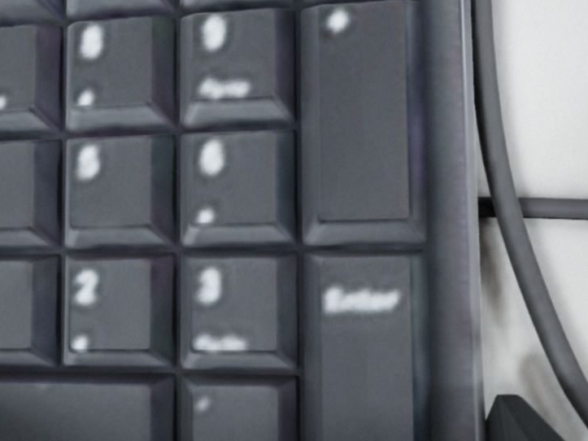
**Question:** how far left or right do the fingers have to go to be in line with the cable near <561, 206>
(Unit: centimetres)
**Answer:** right: 6.1cm

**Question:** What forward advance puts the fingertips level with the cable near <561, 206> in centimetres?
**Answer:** 2.9cm

